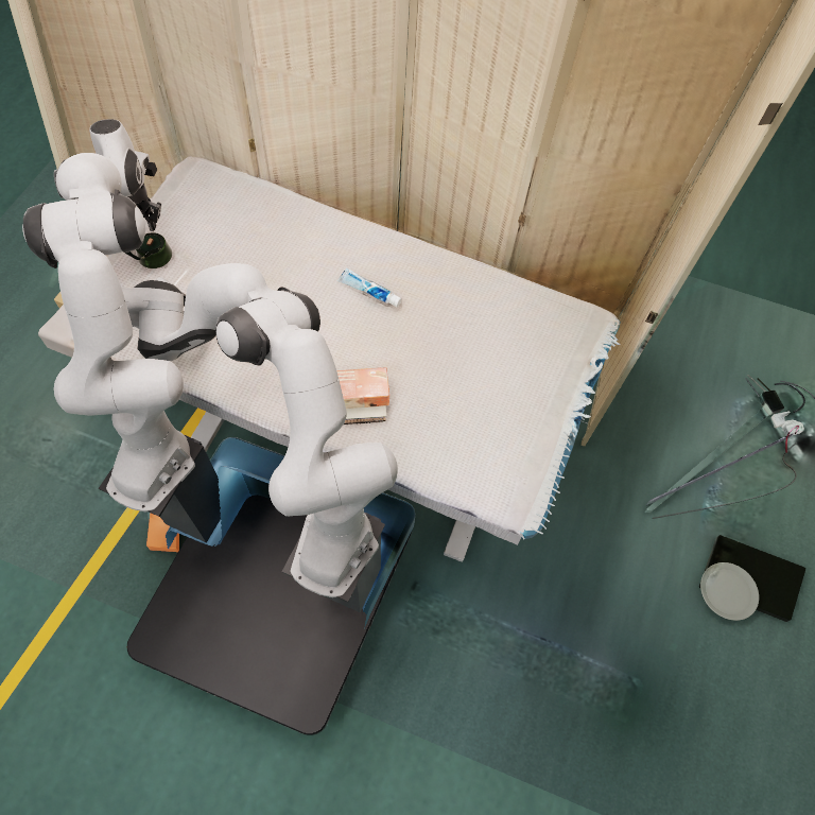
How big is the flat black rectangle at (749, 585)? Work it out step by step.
Actual span ~ 31.1 cm
Endpoints: (704, 570), (795, 602)
Apparent span = sqrt((795 - 704)**2 + (602 - 570)**2) = 96 px
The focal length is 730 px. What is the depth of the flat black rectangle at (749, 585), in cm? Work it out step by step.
Distance from the camera = focal length * actual span / apparent span = 730 * 31.1 / 96 = 236.5 cm
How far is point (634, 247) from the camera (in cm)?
240.1
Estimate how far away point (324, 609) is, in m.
2.27
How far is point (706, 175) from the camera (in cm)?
200.8
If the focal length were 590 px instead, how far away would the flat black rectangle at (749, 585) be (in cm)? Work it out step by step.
Distance from the camera = focal length * actual span / apparent span = 590 * 31.1 / 96 = 191.1 cm
